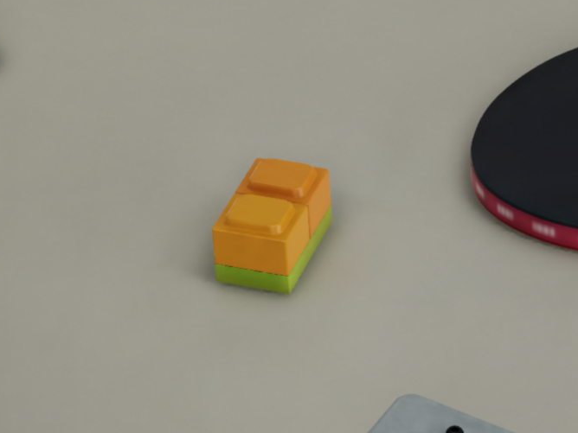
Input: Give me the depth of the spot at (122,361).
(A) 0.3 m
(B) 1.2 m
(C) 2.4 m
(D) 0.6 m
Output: B
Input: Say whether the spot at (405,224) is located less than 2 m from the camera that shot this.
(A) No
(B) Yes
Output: B
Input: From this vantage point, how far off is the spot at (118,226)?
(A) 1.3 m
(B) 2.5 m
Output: A
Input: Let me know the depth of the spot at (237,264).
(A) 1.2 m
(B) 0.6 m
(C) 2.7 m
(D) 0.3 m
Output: A
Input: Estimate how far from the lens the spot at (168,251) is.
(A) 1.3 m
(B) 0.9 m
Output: A
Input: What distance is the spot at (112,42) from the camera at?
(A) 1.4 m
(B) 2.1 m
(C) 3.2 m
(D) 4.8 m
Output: A
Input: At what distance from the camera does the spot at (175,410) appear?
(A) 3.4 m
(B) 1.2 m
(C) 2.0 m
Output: B
